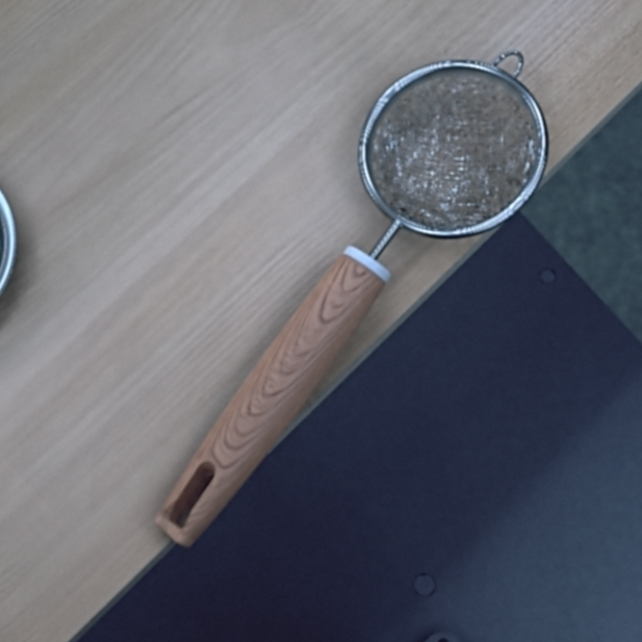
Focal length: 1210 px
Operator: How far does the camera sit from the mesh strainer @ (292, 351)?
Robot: Approximately 42.8 centimeters.
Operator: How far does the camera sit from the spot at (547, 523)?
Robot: Approximately 68.6 centimeters.
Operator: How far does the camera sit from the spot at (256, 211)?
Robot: Approximately 46.6 centimeters.
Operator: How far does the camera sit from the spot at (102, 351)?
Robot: Approximately 45.3 centimeters.
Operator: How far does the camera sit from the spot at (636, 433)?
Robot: Approximately 69.9 centimeters.
